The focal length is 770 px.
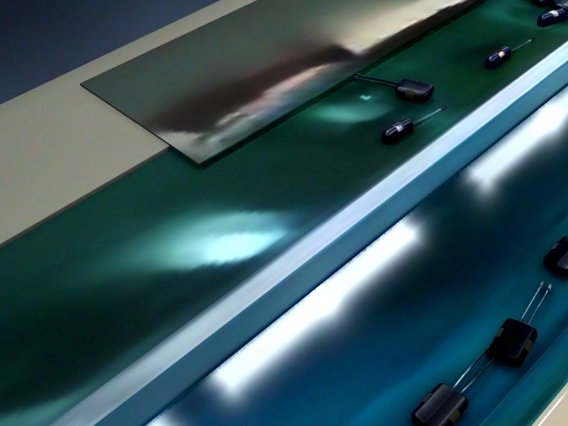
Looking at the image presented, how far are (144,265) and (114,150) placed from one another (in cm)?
38.0

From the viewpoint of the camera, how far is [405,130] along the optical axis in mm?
1774

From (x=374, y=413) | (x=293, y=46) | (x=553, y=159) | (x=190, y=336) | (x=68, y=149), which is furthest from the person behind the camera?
(x=293, y=46)

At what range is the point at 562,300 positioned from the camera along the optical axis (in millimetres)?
1385

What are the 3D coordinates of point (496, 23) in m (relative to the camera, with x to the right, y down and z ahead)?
(0.596, -0.532, 2.144)

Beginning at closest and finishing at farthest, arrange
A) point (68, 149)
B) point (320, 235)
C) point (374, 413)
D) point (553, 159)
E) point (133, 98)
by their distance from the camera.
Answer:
point (374, 413) < point (320, 235) < point (553, 159) < point (68, 149) < point (133, 98)

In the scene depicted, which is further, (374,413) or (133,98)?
(133,98)

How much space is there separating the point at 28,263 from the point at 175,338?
1.233 ft

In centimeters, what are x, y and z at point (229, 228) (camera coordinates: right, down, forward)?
(-11.2, 3.1, 158.6)

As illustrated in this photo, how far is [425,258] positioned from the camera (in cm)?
148.6

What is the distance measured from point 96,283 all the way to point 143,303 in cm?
11.0

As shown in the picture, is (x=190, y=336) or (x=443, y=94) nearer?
(x=190, y=336)

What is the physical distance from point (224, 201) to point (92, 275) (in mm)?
314

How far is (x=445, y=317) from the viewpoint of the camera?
1.374 m

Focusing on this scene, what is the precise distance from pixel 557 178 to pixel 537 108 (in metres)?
0.257

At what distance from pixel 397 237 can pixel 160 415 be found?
0.579 meters

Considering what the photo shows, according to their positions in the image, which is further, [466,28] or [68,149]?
[466,28]

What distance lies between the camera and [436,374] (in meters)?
1.284

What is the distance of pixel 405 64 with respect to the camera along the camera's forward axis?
79.25 inches

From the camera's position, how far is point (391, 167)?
5.576 feet

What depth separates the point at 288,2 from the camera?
7.421 ft

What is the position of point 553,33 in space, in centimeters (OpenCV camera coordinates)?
(74.0, -49.4, 208.9)

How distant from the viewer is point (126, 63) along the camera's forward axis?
6.740 ft
